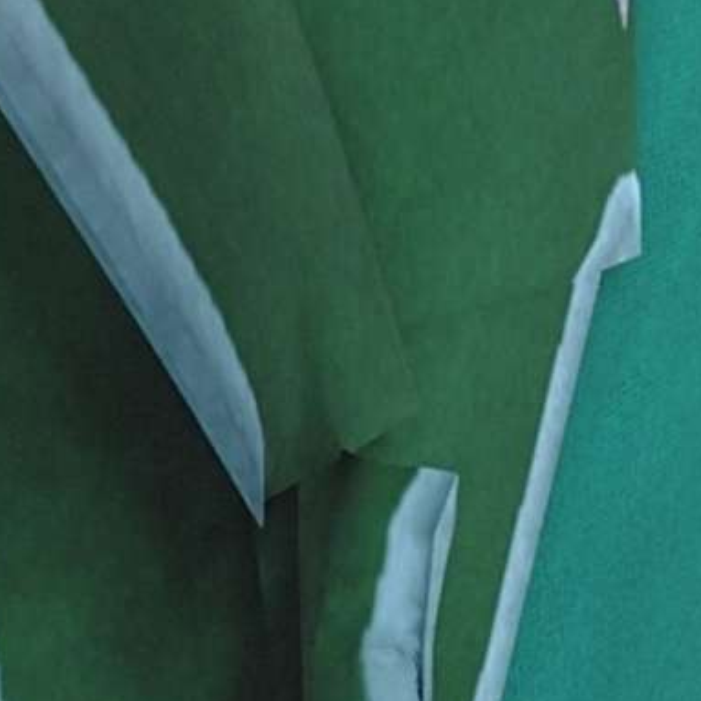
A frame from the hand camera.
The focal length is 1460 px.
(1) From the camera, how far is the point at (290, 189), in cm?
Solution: 15.6
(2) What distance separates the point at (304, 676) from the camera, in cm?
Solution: 17.6
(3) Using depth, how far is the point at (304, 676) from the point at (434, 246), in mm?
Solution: 59
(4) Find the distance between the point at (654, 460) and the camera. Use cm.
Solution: 25.8
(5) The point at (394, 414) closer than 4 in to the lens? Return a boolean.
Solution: False
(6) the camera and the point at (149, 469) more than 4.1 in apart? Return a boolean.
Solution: True
